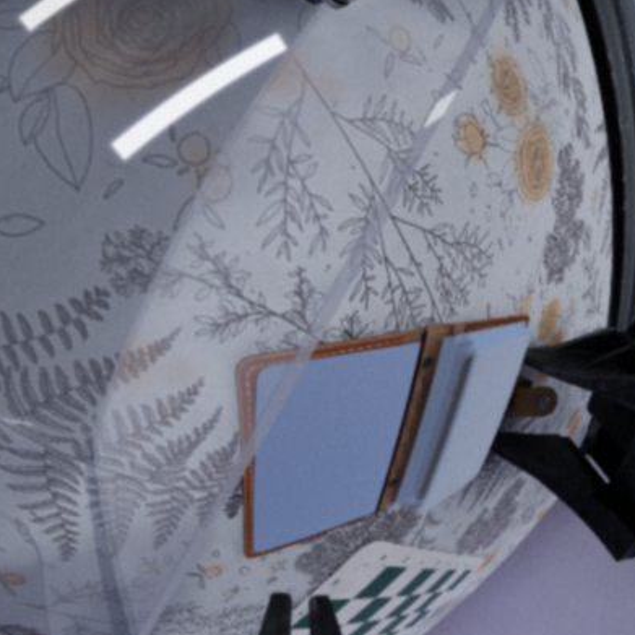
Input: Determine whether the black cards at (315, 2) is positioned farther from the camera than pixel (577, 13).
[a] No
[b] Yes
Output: a
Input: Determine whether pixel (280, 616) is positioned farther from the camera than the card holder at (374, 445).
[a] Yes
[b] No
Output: b
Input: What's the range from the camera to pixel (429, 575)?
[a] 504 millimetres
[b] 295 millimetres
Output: b
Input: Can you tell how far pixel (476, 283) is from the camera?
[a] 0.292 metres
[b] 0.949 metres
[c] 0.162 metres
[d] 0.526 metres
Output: c
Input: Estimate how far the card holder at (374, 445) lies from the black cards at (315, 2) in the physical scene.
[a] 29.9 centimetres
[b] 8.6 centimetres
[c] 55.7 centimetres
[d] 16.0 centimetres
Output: d
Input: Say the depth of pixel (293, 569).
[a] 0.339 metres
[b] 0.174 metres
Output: b
